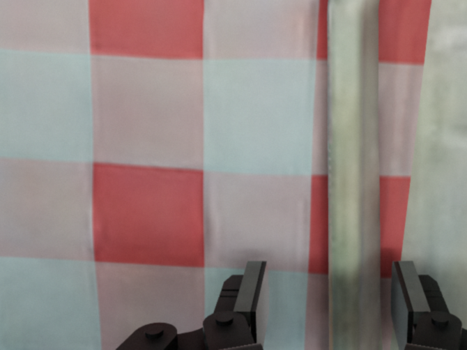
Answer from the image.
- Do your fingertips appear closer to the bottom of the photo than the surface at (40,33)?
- Yes.
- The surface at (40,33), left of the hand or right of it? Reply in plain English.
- Should be left.
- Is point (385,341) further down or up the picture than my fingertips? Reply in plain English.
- In the picture, point (385,341) appears further down.
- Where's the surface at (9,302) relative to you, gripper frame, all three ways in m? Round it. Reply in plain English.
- I'd say 0.12 metres left, 0.02 metres down and 0.02 metres forward.
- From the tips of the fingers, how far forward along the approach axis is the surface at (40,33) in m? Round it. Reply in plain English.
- Around 0.02 metres to go.
